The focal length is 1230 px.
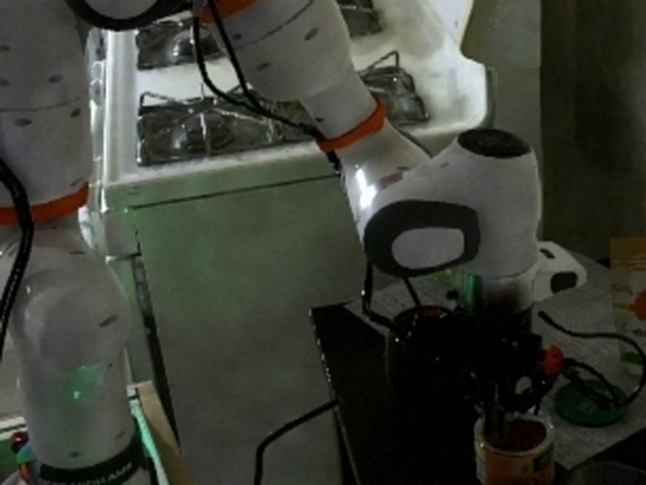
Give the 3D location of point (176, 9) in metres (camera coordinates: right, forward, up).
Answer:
(-0.121, 1.012, 0.192)

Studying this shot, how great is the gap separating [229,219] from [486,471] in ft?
1.967

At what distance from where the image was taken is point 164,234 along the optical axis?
179.4cm

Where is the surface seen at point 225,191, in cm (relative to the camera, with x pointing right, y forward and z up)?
(-14.2, 178.7, 7.4)

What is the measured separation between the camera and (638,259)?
147.1 centimetres

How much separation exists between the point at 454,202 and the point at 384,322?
0.157 m

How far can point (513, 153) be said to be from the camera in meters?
1.176

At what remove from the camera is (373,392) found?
1564 mm

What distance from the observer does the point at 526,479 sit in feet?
4.472

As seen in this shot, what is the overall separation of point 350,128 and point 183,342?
737mm

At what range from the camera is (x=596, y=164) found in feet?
6.821

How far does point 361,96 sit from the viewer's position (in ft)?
4.044

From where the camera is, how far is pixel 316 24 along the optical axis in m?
1.070

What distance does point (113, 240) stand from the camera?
5.861 feet

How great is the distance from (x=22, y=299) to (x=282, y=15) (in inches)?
13.39

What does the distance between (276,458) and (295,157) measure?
0.546 meters

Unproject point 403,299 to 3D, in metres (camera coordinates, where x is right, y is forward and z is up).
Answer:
(0.112, 1.738, -0.081)

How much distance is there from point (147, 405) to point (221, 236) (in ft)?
1.032
